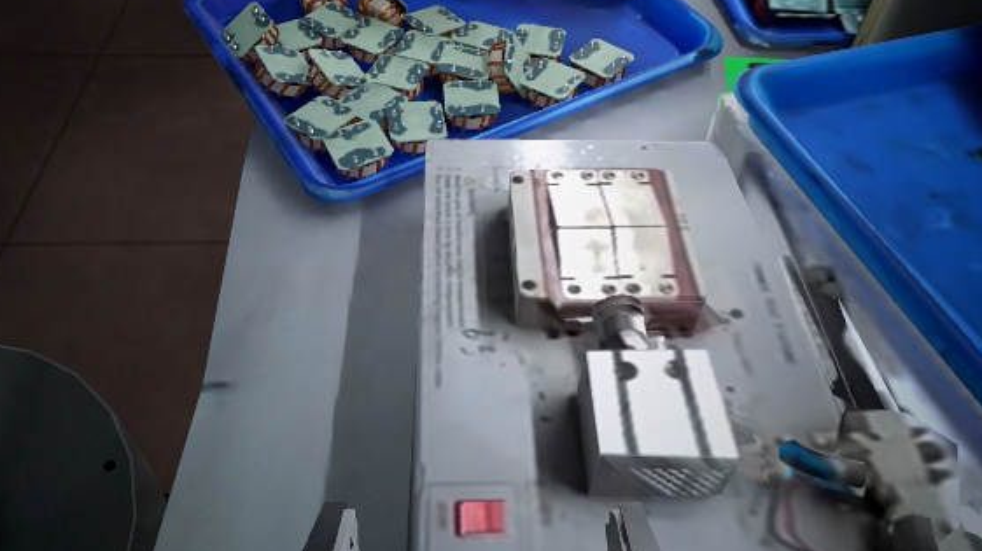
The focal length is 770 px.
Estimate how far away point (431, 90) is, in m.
0.54
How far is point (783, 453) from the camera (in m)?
0.29
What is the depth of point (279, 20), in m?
0.58
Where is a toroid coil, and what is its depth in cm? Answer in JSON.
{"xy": [333, 118], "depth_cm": 48.8}
